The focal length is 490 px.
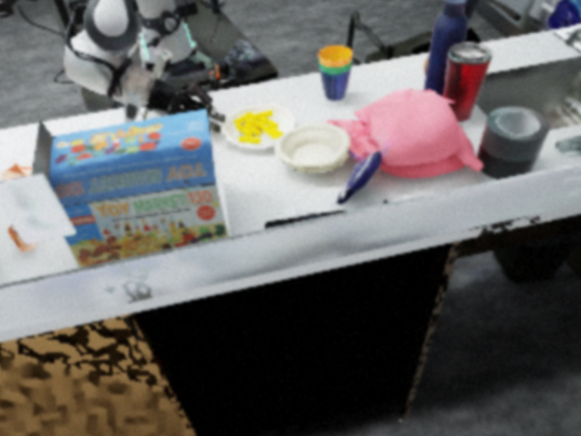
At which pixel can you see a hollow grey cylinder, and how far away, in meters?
(520, 149), 0.950 meters

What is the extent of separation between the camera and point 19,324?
81.4cm

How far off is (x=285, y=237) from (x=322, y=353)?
46.5cm

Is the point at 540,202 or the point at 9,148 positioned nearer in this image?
the point at 540,202

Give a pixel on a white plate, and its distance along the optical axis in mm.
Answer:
(284, 126), 1187 mm

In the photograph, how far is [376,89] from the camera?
127.9cm

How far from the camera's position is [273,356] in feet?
3.700

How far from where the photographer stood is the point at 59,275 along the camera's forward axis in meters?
0.765

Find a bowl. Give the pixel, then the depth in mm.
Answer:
(320, 144), 1116 mm

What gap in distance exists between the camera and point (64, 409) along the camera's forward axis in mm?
1045

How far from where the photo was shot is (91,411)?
3.479 ft

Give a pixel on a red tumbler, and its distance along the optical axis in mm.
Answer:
[467, 77], 1074 mm

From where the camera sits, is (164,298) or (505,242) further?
(505,242)

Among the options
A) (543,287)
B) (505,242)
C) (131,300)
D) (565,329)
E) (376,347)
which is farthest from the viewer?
(543,287)

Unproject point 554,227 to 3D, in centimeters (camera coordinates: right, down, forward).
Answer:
(79.4, 3.3, 148.3)

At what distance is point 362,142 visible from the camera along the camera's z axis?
1.032m

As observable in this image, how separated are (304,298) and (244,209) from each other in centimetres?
21.9

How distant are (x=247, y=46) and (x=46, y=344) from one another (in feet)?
4.023

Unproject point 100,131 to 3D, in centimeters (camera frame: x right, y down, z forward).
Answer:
(-34.5, -15.5, 90.4)

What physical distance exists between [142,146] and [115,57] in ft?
1.069

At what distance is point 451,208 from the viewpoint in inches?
34.15

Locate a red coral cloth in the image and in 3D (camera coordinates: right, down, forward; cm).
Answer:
(400, 137), at (21.4, -15.5, 97.4)
